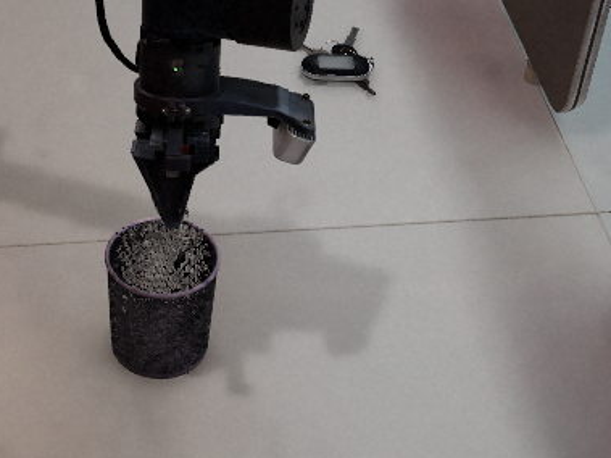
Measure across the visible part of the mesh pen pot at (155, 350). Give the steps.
Actual size ≈ 8.3 cm
Opposite edges: (108, 298), (214, 298)
Size in pixels = 214 − 108 = 106 px
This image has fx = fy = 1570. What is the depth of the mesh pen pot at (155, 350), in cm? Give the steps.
Depth = focal length × actual size / size in pixels = 1570 × 8.3 / 106 = 122.9 cm
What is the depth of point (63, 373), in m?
1.261
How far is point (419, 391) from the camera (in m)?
1.263
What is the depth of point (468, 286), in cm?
135.3
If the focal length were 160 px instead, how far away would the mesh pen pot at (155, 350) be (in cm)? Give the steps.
Depth = focal length × actual size / size in pixels = 160 × 8.3 / 106 = 12.5 cm
